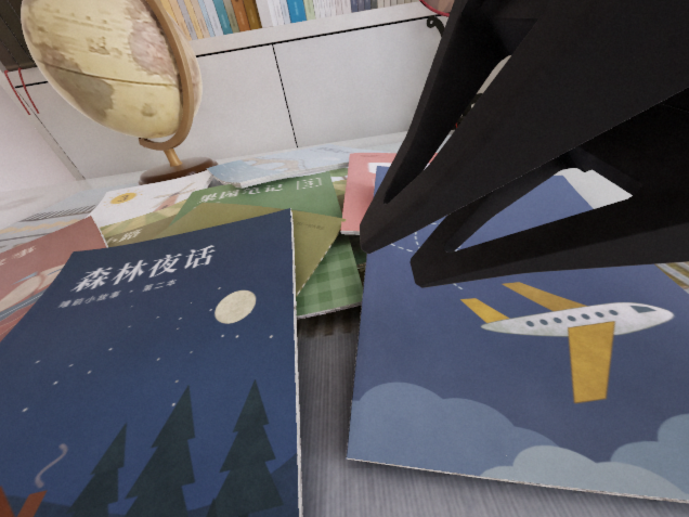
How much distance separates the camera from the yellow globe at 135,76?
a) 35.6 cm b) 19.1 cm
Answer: a)
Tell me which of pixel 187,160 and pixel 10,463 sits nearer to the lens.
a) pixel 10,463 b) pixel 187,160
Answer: a)
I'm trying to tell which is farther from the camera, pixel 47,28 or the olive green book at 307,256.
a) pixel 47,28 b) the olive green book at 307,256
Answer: a)
